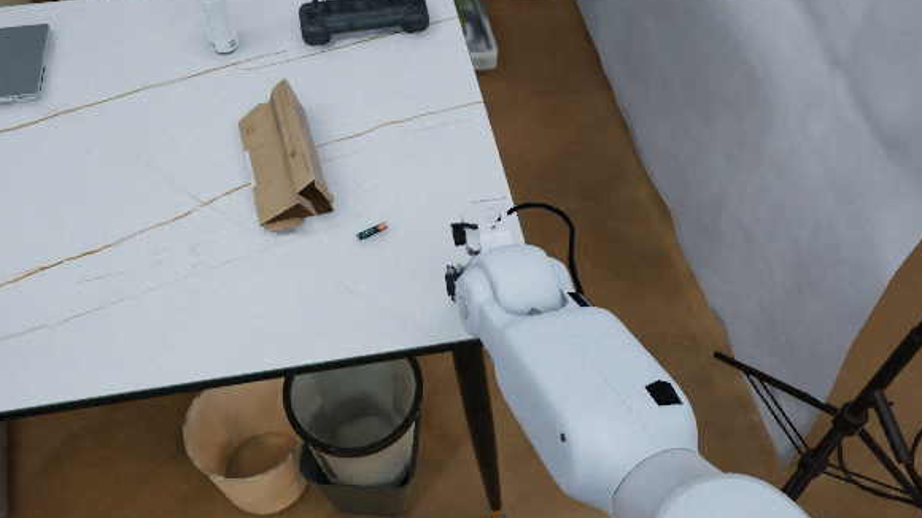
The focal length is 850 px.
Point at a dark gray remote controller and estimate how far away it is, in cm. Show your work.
Position in the image: (310, 16)
Edges: (300, 23), (427, 7)
Apparent span = √((427 − 300)² + (23 − 7)²) = 128 px
True span ≈ 20.9 cm
Depth = focal length × true span ÷ apparent span = 850 × 20.9 ÷ 128 = 138.8 cm
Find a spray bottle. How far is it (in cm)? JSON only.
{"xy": [221, 23], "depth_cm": 133.0}
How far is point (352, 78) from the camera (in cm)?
134.9
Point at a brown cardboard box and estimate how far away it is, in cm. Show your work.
Position in the image: (283, 166)
Edges: (246, 166), (314, 144)
Apparent span = √((314 − 246)² + (166 − 144)²) = 71 px
True span ≈ 10.2 cm
Depth = focal length × true span ÷ apparent span = 850 × 10.2 ÷ 71 = 122.1 cm
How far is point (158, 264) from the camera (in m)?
1.131
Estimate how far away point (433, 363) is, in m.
1.892
